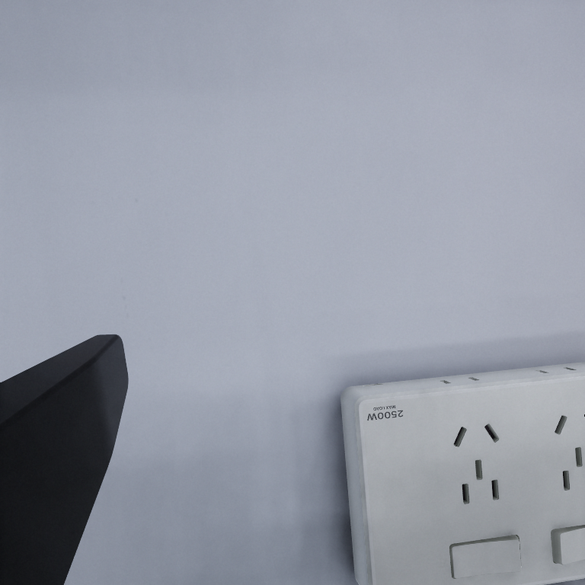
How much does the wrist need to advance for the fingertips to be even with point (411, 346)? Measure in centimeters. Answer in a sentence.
Point (411, 346) lies ahead of the gripper tips, along the gripper axis, by 14.8 cm.
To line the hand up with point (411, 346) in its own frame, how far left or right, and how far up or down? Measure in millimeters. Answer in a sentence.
To center point (411, 346) on the tool axis, the gripper moves 37 mm right and 78 mm down.
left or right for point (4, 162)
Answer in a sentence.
To reach point (4, 162), the hand has to go left.
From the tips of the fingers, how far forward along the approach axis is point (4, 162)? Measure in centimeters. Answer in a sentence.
In the pointing direction, the distance still to close between the jaws and point (4, 162) is 15.4 cm.
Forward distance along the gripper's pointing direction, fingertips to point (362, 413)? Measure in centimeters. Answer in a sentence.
The forward offset of point (362, 413) from the gripper's fingertips along the approach axis is 11.2 cm.
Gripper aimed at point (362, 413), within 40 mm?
no
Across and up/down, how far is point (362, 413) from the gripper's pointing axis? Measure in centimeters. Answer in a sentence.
The in-plane displacement from the gripper axis to point (362, 413) amounts to 1.3 cm right and 8.8 cm down.
